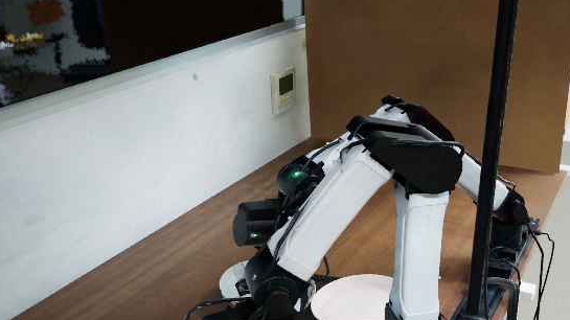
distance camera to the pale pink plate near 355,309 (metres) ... 1.21
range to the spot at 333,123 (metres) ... 2.12
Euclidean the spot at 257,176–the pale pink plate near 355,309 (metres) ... 0.73
